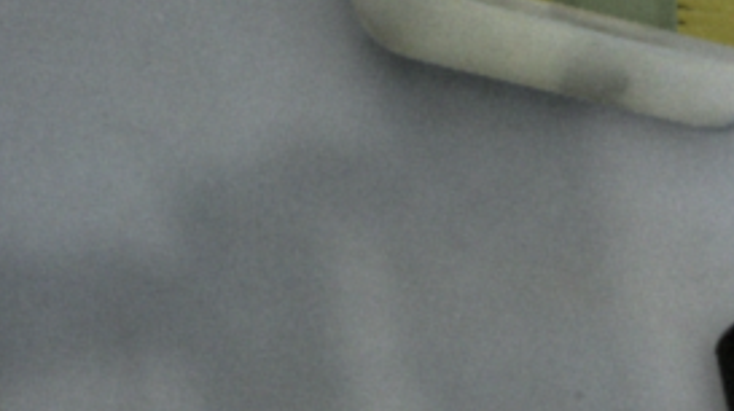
sensor-to-off-white plastic tub at <576, 41> distance: 176 centimeters
sensor-to-point at <576, 79> distance: 179 centimeters
sensor-to-point at <614, 14> distance: 179 centimeters
sensor-to-point at <482, 114> distance: 178 centimeters
